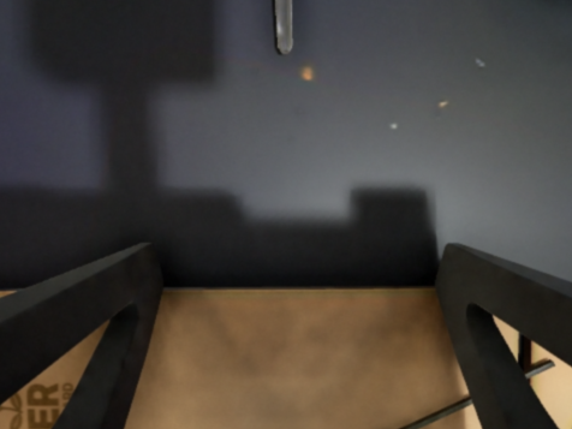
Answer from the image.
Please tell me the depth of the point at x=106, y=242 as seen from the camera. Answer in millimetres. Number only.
90
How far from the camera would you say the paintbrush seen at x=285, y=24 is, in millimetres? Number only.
82
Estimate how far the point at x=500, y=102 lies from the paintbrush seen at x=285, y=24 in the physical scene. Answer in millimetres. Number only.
59
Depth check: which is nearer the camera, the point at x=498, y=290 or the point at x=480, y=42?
point at x=498, y=290
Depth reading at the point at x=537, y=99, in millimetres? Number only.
88
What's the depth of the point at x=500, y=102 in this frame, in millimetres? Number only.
88
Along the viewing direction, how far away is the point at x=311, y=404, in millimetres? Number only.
89
